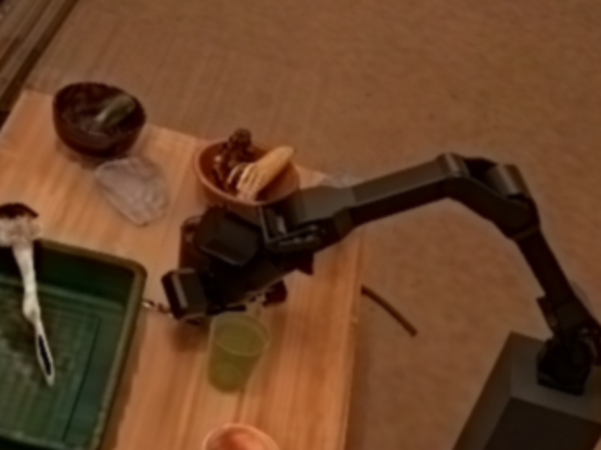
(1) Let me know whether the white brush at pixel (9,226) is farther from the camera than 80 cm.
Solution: yes
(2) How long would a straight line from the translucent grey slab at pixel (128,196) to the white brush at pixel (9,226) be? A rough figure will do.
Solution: roughly 30 cm
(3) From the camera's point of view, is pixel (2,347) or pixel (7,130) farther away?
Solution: pixel (7,130)
